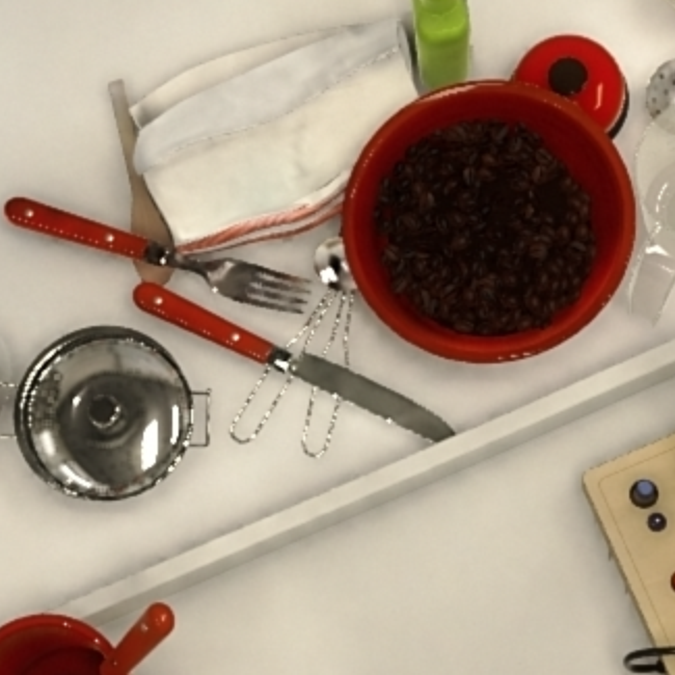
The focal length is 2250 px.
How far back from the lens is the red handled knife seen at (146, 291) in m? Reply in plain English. 1.30 metres or so.
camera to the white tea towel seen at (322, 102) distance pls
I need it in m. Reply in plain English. Around 1.30 metres.
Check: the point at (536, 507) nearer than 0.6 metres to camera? no
